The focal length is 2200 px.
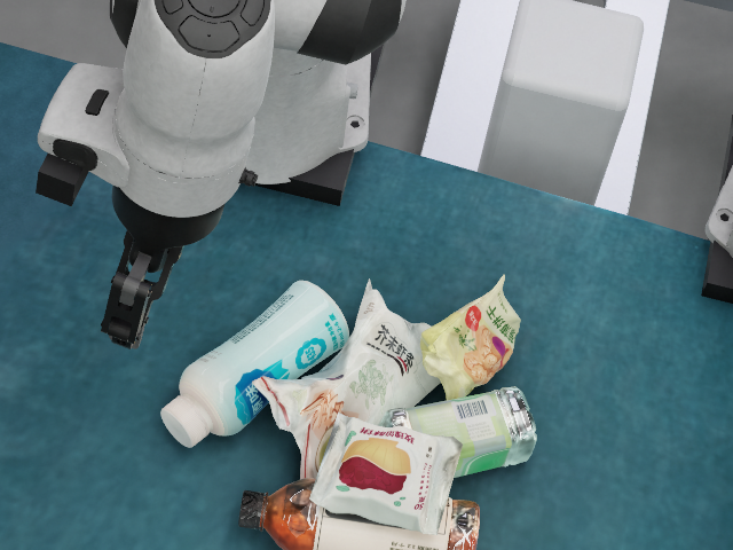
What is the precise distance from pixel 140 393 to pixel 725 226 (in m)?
0.539

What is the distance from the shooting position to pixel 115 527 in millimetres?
1787

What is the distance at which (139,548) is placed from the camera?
1780mm

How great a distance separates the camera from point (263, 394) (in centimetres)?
179.2

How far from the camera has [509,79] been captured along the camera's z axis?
2017 millimetres

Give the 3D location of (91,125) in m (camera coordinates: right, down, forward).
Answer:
(-0.174, -0.095, 1.394)

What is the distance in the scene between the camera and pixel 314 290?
1.837 meters

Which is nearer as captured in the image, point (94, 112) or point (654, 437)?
point (94, 112)

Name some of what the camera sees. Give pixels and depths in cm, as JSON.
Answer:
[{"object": "yellow snack bag", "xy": [494, 330], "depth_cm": 184.2}, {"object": "white square snack packet", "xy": [414, 468], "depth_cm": 174.0}]

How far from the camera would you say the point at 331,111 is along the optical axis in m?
1.902

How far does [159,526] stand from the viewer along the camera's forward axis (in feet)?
5.876

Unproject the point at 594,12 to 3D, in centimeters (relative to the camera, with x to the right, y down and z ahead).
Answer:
(21.4, -24.6, 205.9)

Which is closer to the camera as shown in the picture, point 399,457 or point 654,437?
point 399,457

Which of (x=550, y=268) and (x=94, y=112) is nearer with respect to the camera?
(x=94, y=112)

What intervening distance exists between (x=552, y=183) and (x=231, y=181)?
78.6cm

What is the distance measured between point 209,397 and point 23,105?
1.208ft

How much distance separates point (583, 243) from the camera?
196.5cm

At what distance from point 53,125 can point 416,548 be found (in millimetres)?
519
